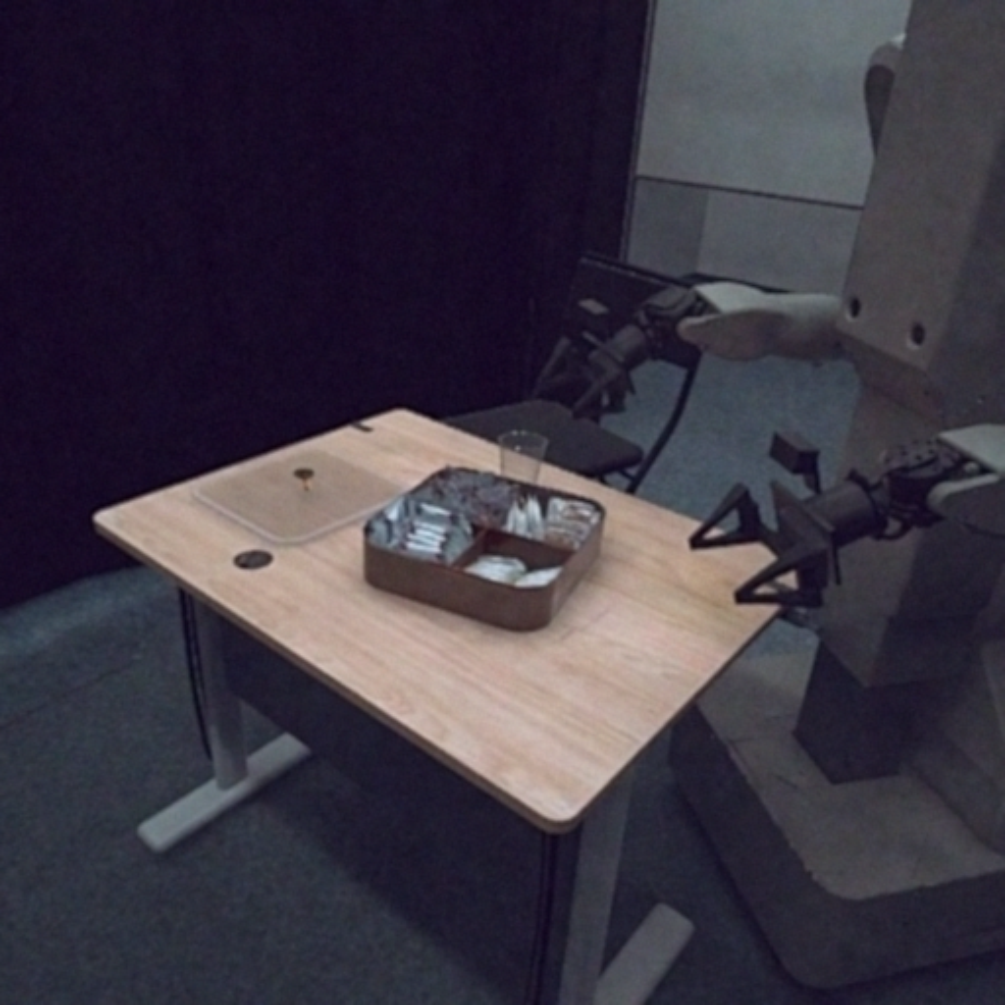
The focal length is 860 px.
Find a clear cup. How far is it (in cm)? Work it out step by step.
Position in the image: (527, 456)
Opposite edges: (500, 451), (541, 460)
Span in pixels = sqrt((541 - 500)^2 + (460 - 451)^2) = 42 px
True span: about 6.1 cm
Depth = focal length * true span / span in pixels = 860 * 6.1 / 42 = 124.9 cm
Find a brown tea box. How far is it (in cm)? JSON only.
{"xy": [430, 591], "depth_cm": 101.9}
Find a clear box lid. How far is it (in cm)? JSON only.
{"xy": [317, 479], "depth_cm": 130.1}
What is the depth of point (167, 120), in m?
1.853
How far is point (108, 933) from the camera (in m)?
1.296
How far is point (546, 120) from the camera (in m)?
2.618
